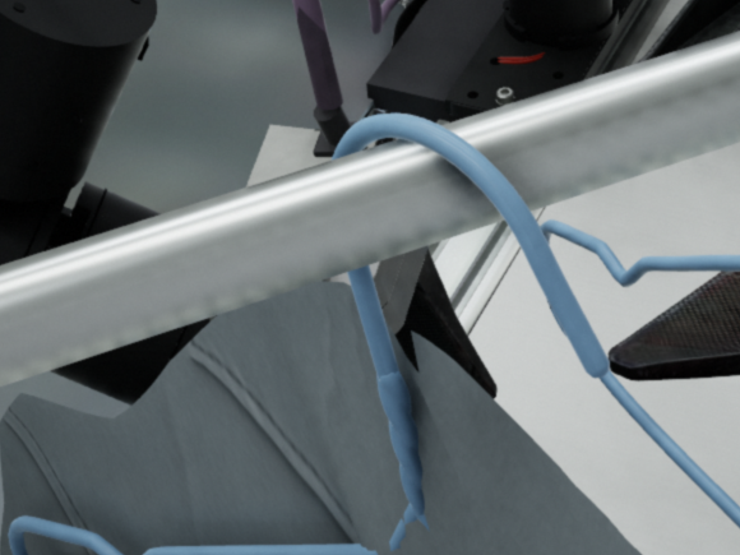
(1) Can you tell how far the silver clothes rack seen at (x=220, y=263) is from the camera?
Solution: ~32.9 cm
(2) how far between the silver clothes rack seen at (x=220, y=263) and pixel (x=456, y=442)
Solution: ~7.7 cm
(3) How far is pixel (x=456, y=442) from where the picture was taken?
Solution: ~38.5 cm
